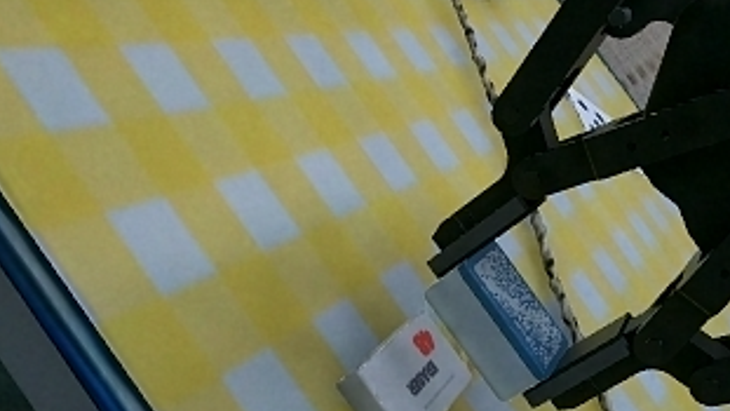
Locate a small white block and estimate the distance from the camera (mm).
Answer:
(390, 386), 298 mm

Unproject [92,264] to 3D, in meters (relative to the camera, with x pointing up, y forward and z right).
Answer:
(-0.015, 0.246, -0.070)

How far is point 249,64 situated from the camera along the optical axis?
1.250 feet

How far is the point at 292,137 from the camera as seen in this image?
371 millimetres

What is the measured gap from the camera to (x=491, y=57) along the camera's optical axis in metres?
0.62

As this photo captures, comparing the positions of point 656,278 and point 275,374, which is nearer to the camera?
point 275,374

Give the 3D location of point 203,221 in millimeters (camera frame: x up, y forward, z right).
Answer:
(-5, 295, -50)

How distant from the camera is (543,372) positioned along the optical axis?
278 millimetres

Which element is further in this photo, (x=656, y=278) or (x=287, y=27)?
(x=656, y=278)

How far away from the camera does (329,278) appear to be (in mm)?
331

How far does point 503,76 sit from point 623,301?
0.17 meters

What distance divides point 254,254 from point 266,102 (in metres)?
0.09

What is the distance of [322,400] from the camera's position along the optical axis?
28.5 cm

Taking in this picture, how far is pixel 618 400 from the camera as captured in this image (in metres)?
0.46

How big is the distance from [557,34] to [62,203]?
0.14 meters

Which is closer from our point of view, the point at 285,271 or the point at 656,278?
the point at 285,271

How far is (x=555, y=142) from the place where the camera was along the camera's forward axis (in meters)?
0.28

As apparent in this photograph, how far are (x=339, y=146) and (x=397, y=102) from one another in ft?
0.27
